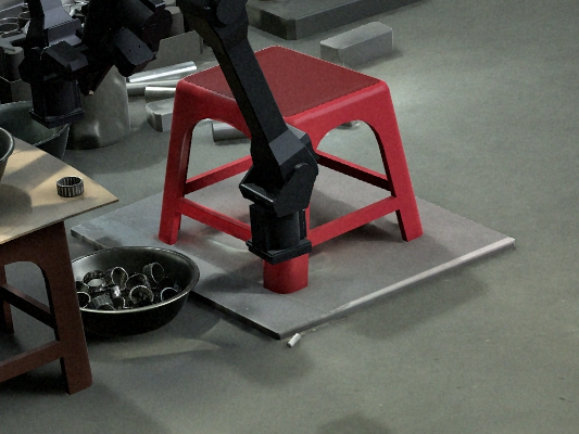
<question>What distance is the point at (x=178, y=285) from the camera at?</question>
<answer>I'd estimate 3.20 m.</answer>
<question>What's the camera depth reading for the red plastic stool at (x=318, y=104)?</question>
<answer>It's 3.17 m away.</answer>
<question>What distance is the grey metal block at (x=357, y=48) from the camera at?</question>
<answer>4.04 m from the camera.</answer>
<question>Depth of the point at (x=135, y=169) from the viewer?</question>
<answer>About 3.68 m.</answer>
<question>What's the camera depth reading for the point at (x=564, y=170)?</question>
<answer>That's 3.56 m.</answer>
